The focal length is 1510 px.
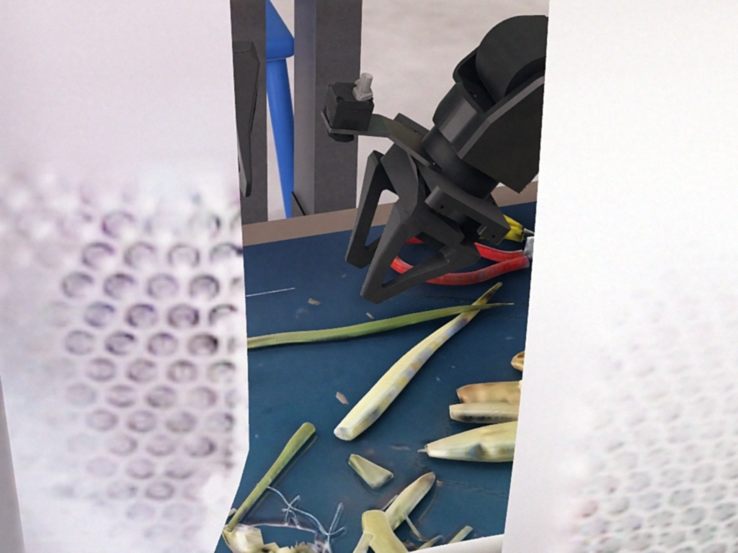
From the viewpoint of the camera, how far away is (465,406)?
0.97 meters

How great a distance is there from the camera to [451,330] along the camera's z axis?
104.6 centimetres

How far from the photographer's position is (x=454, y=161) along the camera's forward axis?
0.96 meters

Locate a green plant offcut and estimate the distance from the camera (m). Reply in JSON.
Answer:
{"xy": [299, 437], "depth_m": 0.951}

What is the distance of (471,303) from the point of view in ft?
3.57

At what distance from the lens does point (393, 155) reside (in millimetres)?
990

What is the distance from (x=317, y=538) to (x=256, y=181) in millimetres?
664

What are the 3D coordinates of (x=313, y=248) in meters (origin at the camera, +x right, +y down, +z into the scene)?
(-0.042, -0.022, 1.141)

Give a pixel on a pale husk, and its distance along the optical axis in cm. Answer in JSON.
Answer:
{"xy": [373, 399], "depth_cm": 97.3}

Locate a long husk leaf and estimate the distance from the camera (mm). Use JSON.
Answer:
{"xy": [336, 333], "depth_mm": 1042}

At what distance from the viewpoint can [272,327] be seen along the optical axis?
3.469ft

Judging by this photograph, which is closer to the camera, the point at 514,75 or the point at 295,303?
the point at 514,75

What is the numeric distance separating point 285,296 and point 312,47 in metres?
0.43

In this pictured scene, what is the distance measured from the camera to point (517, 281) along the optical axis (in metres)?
1.11

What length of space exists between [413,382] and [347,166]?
54.6cm

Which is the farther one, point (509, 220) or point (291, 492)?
point (509, 220)

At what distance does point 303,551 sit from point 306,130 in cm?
71.0

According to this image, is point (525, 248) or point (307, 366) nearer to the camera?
point (307, 366)

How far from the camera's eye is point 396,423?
3.204 feet

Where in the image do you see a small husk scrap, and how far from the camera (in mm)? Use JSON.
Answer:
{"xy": [383, 475], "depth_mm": 929}

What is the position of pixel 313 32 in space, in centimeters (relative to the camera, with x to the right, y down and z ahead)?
(-5.3, -23.2, 143.6)
